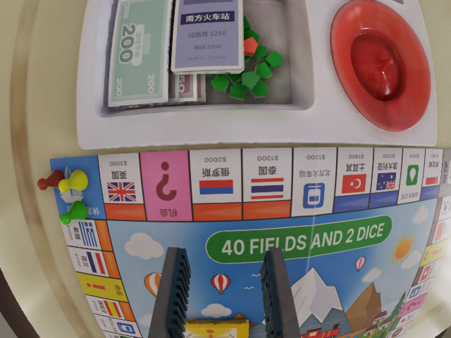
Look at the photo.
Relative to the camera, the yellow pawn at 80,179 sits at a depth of 5.8 in.
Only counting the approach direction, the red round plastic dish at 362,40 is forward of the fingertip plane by 3.8 in.
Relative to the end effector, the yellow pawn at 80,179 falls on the left.
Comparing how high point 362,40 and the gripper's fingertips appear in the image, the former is higher.
